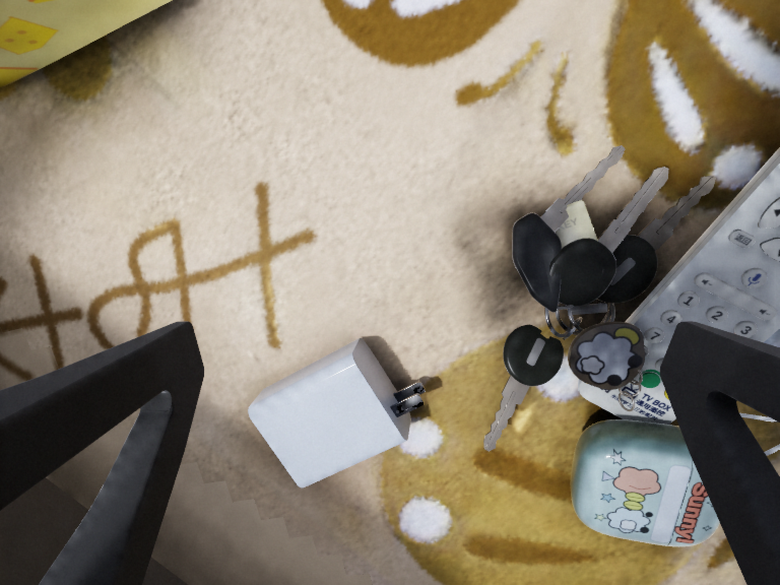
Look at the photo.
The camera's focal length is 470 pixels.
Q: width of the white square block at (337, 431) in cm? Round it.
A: Maybe 7 cm.
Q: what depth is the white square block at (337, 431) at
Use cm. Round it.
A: The white square block at (337, 431) sits about 22 cm away.
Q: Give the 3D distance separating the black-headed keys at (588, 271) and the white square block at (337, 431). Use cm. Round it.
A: approx 14 cm
